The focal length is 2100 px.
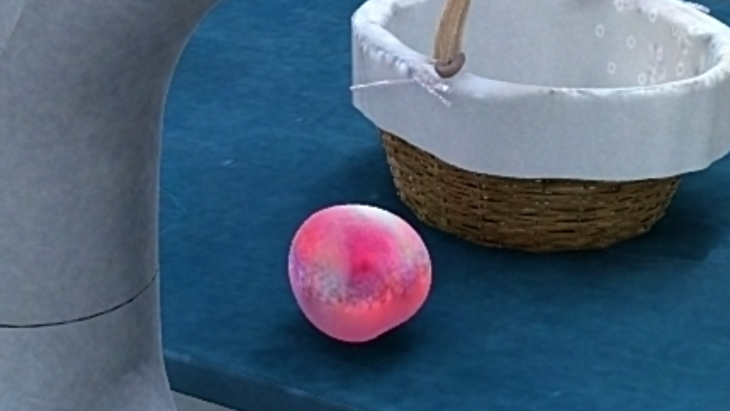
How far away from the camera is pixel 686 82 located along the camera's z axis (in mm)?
1209

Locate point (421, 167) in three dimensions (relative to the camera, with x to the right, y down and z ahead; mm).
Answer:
(34, -23, 1260)

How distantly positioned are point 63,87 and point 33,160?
35 mm

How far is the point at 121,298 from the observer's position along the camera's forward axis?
0.853 metres

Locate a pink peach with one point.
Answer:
[387,269]

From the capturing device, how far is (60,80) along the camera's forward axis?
783 millimetres

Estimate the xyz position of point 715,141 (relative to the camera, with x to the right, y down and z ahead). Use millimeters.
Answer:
(202, -37, 1235)

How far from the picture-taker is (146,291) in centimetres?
87.0

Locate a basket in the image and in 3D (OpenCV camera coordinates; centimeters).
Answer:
(484, 89), at (6.7, -6.6, 119.4)

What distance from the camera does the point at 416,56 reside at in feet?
4.046

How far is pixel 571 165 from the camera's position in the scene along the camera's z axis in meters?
1.207

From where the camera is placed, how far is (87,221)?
0.824 metres

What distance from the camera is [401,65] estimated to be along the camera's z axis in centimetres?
123.2
